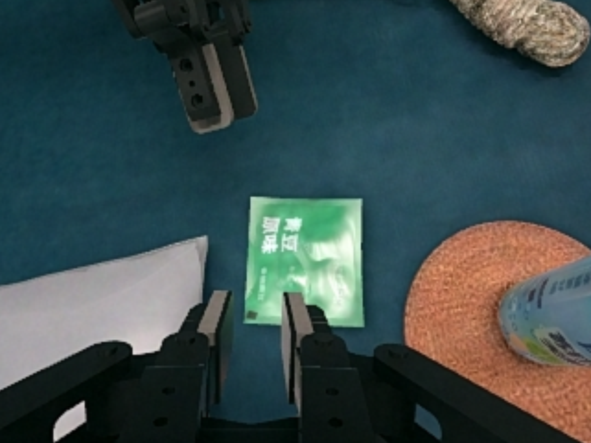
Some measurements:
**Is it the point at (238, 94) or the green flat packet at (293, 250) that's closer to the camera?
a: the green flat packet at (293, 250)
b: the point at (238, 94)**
b: the point at (238, 94)

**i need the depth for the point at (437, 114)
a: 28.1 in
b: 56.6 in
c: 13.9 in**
c: 13.9 in

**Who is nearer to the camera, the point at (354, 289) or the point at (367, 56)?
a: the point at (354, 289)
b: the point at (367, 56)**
a: the point at (354, 289)

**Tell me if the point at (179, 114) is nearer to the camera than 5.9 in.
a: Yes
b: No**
b: No

